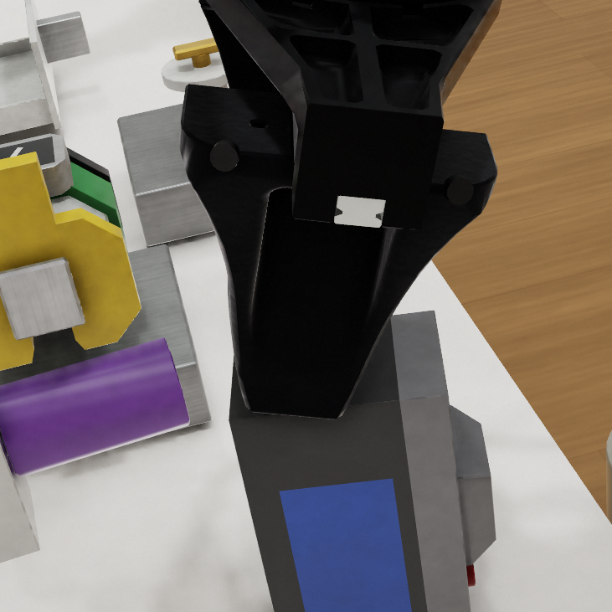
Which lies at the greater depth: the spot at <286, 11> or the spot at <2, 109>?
spot at <2, 109>
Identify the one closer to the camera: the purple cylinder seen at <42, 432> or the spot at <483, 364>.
purple cylinder seen at <42, 432>
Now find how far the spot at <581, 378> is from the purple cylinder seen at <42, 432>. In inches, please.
56
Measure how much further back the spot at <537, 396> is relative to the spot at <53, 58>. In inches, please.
35
